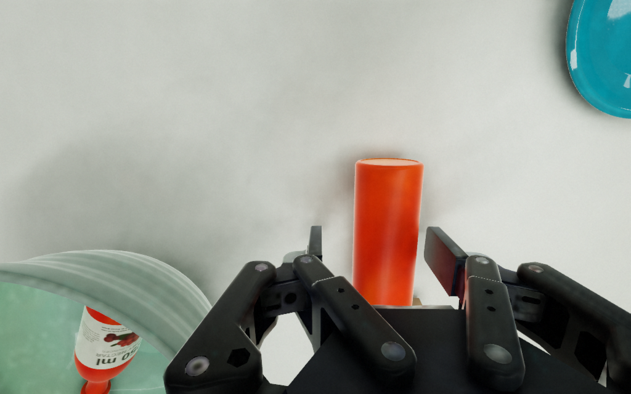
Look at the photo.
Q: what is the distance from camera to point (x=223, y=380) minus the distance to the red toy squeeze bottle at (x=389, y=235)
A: -76 millimeters
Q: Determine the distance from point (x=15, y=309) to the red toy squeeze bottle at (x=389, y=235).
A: 219 millimeters
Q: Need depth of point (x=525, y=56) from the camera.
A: 152 millimeters
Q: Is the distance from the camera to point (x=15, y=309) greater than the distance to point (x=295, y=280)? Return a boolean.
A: True
